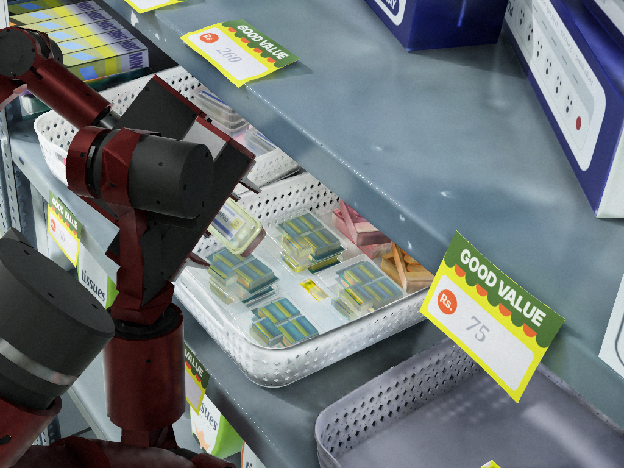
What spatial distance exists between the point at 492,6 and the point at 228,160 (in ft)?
0.933

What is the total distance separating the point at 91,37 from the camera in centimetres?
161.7

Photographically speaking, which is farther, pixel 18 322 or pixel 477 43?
pixel 477 43

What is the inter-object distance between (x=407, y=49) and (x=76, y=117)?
0.398 metres

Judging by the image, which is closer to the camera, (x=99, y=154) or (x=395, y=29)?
(x=99, y=154)

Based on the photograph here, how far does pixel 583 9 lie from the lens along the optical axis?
784 millimetres

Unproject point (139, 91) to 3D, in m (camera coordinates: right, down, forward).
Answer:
(-0.256, -0.212, 1.459)

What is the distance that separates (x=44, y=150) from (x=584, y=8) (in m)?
0.801

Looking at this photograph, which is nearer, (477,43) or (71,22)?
(477,43)

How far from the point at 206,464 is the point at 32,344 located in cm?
40.4

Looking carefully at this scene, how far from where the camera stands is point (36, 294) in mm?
506

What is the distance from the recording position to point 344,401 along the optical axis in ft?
3.223

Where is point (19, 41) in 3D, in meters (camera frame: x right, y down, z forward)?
(-0.325, -0.214, 1.096)

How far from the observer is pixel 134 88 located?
1451mm

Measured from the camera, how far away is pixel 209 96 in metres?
1.465

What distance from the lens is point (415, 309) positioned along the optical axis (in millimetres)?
1143

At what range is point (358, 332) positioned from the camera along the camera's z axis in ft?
3.591
